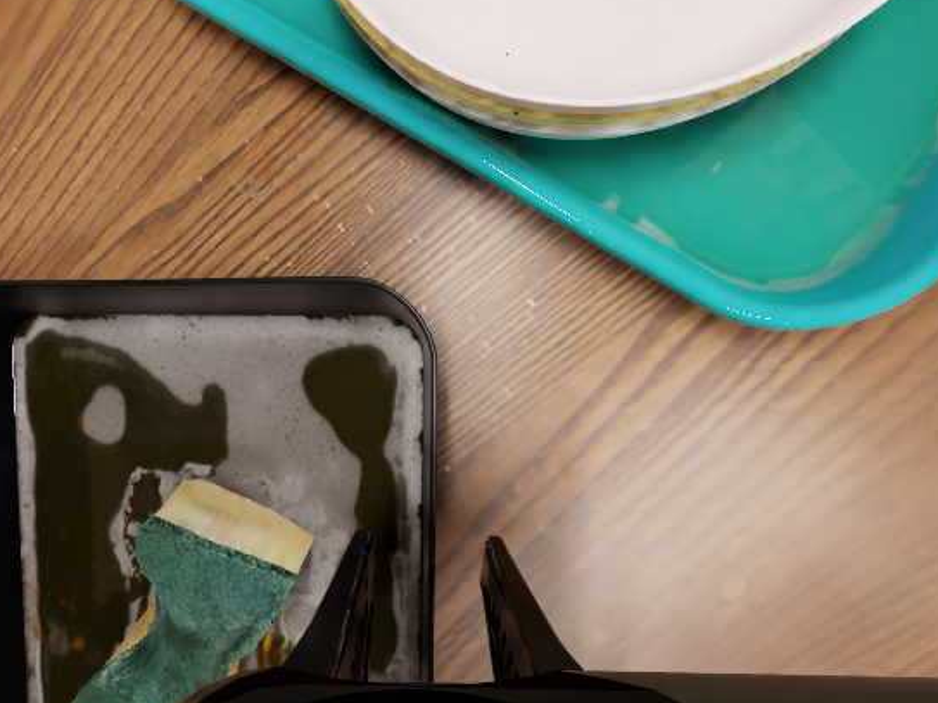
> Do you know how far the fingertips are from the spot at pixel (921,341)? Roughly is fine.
approximately 17 cm
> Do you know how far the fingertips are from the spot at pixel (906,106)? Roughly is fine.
approximately 20 cm
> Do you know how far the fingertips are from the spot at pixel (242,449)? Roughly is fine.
approximately 8 cm
